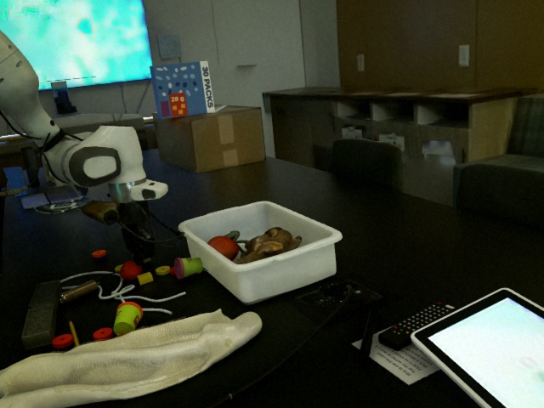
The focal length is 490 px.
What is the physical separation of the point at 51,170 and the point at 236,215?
1.508 ft

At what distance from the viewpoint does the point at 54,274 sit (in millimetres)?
1242

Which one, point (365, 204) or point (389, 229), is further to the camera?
point (365, 204)

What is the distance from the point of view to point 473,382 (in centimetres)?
64.6

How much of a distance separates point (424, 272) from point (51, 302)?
2.608ft

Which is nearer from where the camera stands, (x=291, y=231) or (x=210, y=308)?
(x=210, y=308)

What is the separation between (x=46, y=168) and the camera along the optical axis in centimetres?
238.1

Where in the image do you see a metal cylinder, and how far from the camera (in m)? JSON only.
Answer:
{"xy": [65, 298], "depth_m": 1.061}

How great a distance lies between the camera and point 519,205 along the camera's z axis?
4.242 feet

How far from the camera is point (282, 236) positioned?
1.13 meters

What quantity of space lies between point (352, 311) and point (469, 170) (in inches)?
28.69

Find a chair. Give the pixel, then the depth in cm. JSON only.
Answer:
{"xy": [370, 162], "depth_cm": 183.2}

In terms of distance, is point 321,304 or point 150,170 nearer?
point 321,304

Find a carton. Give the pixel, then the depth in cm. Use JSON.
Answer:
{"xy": [232, 127], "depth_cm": 233.8}

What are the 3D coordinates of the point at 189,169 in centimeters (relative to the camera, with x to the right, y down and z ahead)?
(-39.7, -16.6, 236.9)

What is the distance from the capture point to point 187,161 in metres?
2.37

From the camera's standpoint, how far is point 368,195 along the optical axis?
168.7 cm

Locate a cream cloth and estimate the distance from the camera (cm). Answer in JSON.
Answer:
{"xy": [110, 372], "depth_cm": 76.8}

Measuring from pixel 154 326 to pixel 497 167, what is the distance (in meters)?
1.00

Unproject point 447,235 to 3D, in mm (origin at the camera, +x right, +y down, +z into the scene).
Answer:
(451, 82, 1259)

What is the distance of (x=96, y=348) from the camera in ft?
2.69
